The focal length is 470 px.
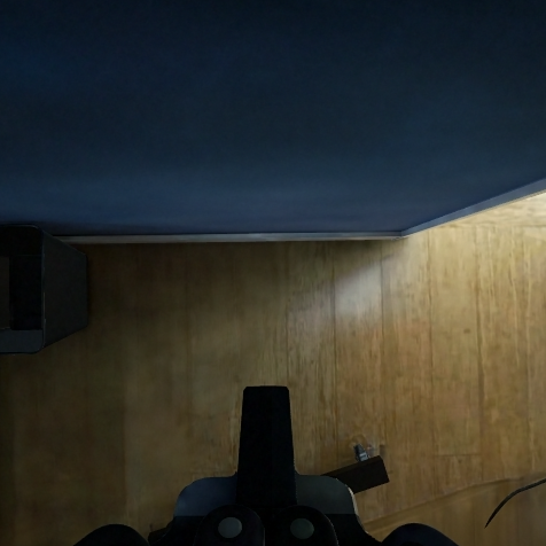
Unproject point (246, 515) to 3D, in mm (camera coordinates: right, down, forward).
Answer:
(-5, 43, 84)

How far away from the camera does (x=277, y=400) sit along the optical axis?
11.8 cm

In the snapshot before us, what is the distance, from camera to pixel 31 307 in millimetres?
1273

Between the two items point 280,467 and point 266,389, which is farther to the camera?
point 266,389

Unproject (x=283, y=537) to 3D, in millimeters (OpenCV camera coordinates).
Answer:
(2, 45, 80)

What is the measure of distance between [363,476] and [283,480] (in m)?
1.233

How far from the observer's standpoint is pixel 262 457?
0.331 ft

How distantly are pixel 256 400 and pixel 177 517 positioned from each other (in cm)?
3.5

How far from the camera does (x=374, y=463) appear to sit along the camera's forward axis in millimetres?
1211

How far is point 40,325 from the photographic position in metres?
1.273

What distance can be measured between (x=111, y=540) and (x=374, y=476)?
126.0 cm

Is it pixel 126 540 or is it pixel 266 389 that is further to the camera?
pixel 266 389

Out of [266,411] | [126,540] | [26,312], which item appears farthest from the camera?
[26,312]

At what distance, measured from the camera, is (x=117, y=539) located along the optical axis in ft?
0.260

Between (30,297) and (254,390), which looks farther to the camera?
(30,297)

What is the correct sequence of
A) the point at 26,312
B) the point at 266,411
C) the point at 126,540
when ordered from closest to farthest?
the point at 126,540, the point at 266,411, the point at 26,312

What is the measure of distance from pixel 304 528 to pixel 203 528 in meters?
0.018

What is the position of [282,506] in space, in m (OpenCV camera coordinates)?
(0.002, 0.045, 0.090)

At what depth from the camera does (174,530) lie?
8.7cm

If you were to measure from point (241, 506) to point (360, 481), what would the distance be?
4.083 feet

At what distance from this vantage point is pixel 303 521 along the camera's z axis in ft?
0.272

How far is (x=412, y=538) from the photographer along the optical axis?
0.080m
